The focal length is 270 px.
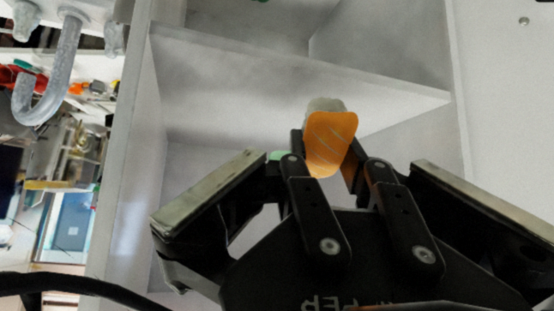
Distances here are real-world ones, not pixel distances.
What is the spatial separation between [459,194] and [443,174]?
0.039ft

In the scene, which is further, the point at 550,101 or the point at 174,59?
the point at 550,101

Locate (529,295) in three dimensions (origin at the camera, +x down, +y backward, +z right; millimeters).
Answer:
(41, -82, 73)

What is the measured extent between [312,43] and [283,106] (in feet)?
1.04

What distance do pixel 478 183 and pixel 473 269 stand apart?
0.578 ft

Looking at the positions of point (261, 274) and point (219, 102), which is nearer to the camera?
point (261, 274)

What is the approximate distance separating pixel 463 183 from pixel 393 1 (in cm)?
28.3

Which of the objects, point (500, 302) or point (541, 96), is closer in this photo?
point (500, 302)

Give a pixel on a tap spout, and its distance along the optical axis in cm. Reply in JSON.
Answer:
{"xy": [52, 100], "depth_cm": 31.0}

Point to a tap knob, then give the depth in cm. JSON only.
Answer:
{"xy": [22, 26], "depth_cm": 30.9}

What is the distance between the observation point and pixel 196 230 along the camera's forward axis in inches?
3.19

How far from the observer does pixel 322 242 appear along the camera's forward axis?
74mm

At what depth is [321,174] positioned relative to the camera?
17.8cm

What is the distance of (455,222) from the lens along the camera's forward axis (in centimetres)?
10.9

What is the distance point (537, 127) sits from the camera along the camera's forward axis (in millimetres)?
231

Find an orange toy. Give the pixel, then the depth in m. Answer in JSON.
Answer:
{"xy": [330, 131], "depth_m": 0.141}

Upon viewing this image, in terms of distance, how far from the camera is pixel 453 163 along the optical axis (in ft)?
0.73

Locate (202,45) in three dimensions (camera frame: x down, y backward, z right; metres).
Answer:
(-0.069, -0.164, -0.047)

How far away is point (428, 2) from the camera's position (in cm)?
26.4

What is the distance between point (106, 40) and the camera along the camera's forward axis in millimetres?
339
